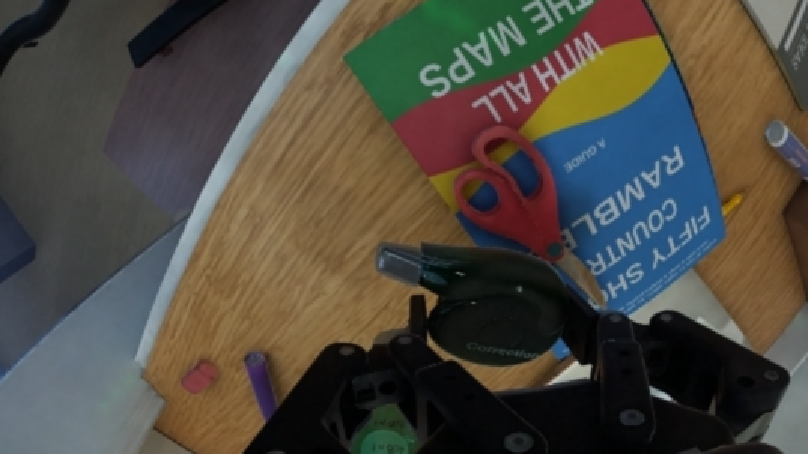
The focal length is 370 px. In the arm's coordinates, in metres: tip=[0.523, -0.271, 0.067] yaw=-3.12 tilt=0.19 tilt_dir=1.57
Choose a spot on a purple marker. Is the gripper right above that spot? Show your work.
Purple marker: pixel (262, 379)
Where the gripper would land: (468, 235)
Offset right in the image ≈ -0.164 m
Offset up in the image ≈ -0.120 m
Image right, in the arm's axes = (cos(yaw), sin(yaw)) = (cos(-3.12), sin(-3.12)) = (-1.000, -0.022)
Image up, in the arm's axes = (-sin(yaw), cos(yaw)) = (0.022, -1.000)
Move = offset right × image right + offset up × image up = -0.164 × (-1.000, -0.022) + (-0.120) × (0.022, -1.000) = (0.161, 0.124) m
New position = tip + move = (0.523, -0.271) + (0.161, 0.124) = (0.684, -0.147) m
Distance to move = √(0.161² + 0.124²) = 0.203 m
Lined up (within 0.02 m)? 0.203 ≥ 0.02, so no
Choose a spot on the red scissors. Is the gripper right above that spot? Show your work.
Red scissors: pixel (534, 224)
Where the gripper would land: (468, 235)
Offset right in the image ≈ 0.030 m
Offset up in the image ≈ 0.025 m
Image right, in the arm's axes = (cos(yaw), sin(yaw)) = (cos(-3.12), sin(-3.12)) = (-1.000, -0.022)
Image up, in the arm's axes = (-sin(yaw), cos(yaw)) = (0.022, -1.000)
Move = offset right × image right + offset up × image up = 0.030 × (-1.000, -0.022) + 0.025 × (0.022, -1.000) = (-0.029, -0.026) m
New position = tip + move = (0.523, -0.271) + (-0.029, -0.026) = (0.494, -0.297) m
Distance to move = √((-0.029)² + (-0.026)²) = 0.039 m
Lined up (within 0.02 m)? 0.039 ≥ 0.02, so no
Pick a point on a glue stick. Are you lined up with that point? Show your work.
Glue stick: pixel (793, 154)
Where the gripper would land: (468, 235)
Offset right in the image ≈ 0.284 m
Offset up in the image ≈ 0.055 m
Image right, in the arm's axes = (cos(yaw), sin(yaw)) = (cos(-3.12), sin(-3.12)) = (-1.000, -0.022)
Image up, in the arm's axes = (-sin(yaw), cos(yaw)) = (0.022, -1.000)
Move = offset right × image right + offset up × image up = 0.284 × (-1.000, -0.022) + 0.055 × (0.022, -1.000) = (-0.283, -0.061) m
New position = tip + move = (0.523, -0.271) + (-0.283, -0.061) = (0.240, -0.332) m
Distance to move = √((-0.283)² + (-0.061)²) = 0.289 m
Lined up (within 0.02 m)? 0.289 ≥ 0.02, so no
